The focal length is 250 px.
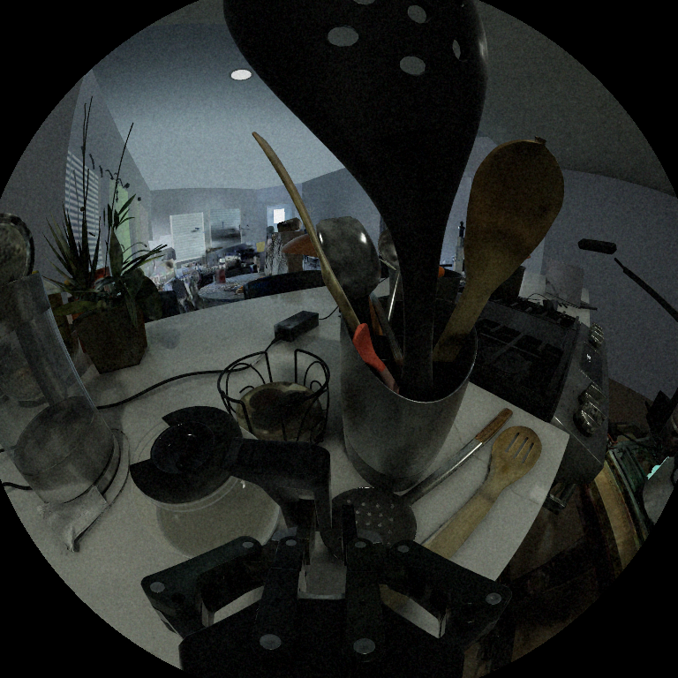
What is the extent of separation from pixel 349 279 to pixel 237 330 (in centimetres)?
42.5

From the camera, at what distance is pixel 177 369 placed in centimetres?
41.5

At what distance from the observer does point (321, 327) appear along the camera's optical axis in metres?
0.599

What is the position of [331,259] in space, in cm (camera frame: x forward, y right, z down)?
(24.3, -0.7, -7.9)

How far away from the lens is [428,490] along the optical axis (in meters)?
0.203

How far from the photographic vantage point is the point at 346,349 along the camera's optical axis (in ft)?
0.610

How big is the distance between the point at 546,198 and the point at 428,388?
13.5 cm

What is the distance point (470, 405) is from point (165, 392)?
482mm

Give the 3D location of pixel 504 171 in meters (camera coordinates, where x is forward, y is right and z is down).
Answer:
(0.089, 0.084, -0.085)

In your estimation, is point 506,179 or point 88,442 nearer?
point 506,179

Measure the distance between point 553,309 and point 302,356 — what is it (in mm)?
838

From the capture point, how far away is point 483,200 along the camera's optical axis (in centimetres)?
10.4

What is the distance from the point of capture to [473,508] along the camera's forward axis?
177 mm

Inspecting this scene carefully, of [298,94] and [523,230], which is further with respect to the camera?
[523,230]

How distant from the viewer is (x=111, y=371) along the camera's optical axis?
0.387m

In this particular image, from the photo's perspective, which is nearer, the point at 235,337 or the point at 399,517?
the point at 399,517

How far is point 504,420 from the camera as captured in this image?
0.275 m
